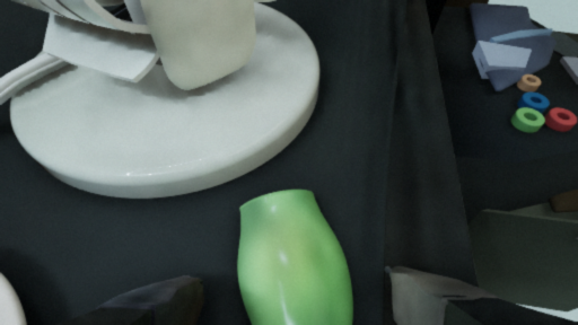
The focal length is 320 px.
What's the range from the camera to the thick red ring near <566, 122>? In cm, please. Number only.
=> 43.8
From where the camera sits, does the green toy ring near <530, 123> lie nearer than point <455, 200>? Return a boolean.
=> False
how far is it the thick red ring near <566, 122> to the green toy ring near <530, 123>
In cm, please. Number only.
=> 5.0
I need to know: is point <309, 269> nearer the camera than the blue toy ring near <535, 97> is? Return a boolean.
=> True
depth from camera for point <76, 239>
In cm, please. Number only.
=> 11.1
Tell me the distance from the viewpoint to point <93, 277>. In cm, please. Number only.
=> 10.3
